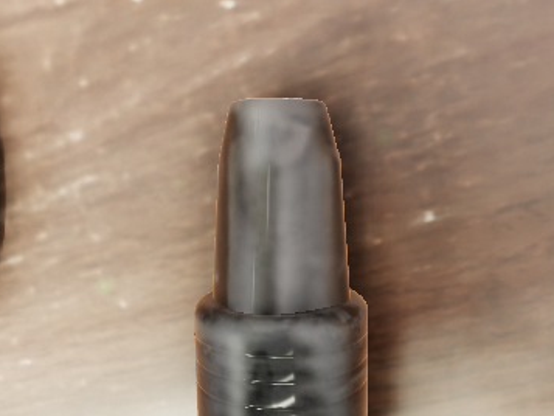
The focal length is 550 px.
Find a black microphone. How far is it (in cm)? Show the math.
Pixel: (284, 413)
Endpoints: (193, 314), (367, 314)
Span in pixels = 367 - 193 = 174 px
Physical span ≈ 3.0 cm
Distance = focal length × physical span / span in pixels = 550 × 3.0 / 174 = 9.5 cm
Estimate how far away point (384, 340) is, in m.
0.117
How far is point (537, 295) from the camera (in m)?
0.110
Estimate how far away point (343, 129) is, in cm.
10.9
